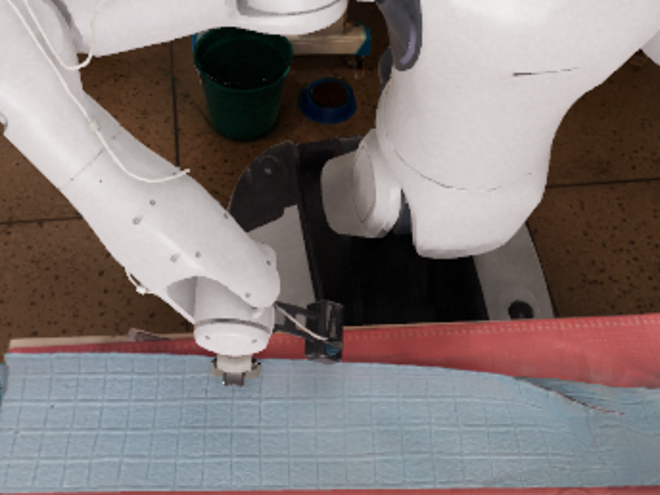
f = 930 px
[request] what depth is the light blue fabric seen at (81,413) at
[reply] 43 in
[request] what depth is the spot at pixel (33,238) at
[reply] 86 in
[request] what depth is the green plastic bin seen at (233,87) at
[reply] 88 in
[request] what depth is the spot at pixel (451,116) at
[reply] 41 in
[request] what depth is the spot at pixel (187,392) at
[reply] 44 in
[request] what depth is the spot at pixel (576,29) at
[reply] 34 in
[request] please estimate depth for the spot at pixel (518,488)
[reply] 43 in
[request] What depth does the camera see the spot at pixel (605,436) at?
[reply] 45 in
